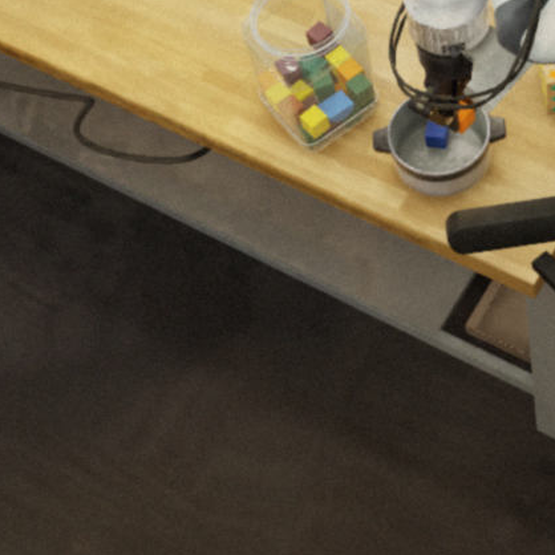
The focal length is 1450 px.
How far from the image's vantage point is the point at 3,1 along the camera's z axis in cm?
203.9

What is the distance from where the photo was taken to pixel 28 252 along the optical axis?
2726mm

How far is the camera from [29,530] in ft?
8.104

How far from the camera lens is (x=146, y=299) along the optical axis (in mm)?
2633

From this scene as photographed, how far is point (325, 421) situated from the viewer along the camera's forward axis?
2460mm

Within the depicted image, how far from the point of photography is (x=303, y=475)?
7.950 ft

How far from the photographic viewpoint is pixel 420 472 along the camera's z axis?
2.388 metres

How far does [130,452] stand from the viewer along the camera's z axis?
2.501 m

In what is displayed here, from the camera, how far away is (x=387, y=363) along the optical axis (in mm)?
2488
